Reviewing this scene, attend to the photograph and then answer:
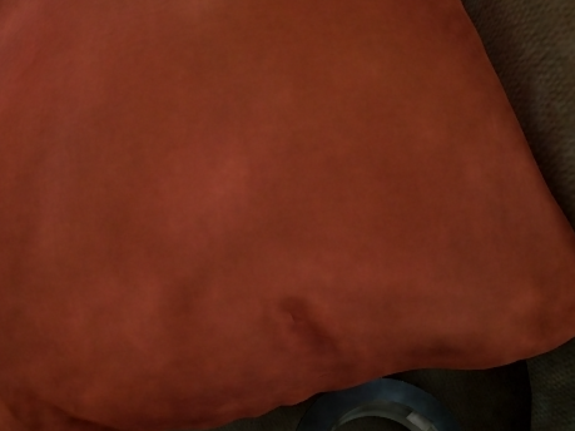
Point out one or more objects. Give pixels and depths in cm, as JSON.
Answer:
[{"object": "orange pillow", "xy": [244, 158], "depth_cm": 11.6}, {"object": "blue tape roll", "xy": [419, 410], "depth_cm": 21.3}]

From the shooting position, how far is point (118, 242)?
117mm

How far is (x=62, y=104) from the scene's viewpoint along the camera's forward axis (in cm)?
12.6

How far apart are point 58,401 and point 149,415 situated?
0.04m

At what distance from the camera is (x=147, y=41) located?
123mm

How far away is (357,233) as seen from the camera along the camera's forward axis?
0.384ft

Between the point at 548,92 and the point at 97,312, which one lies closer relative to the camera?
the point at 97,312

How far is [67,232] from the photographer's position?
0.392 ft

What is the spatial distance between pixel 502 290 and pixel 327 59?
9.3 cm

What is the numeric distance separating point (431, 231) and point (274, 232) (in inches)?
1.88

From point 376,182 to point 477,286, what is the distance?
0.157 ft

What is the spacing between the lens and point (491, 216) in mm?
121

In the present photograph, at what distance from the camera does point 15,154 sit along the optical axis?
129mm

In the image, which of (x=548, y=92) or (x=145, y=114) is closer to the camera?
(x=145, y=114)

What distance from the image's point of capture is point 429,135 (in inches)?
4.71

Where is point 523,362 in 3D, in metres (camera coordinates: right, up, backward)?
(0.165, -0.099, -0.235)

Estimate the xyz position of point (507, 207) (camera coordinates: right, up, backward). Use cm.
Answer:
(7.4, 0.4, -12.2)
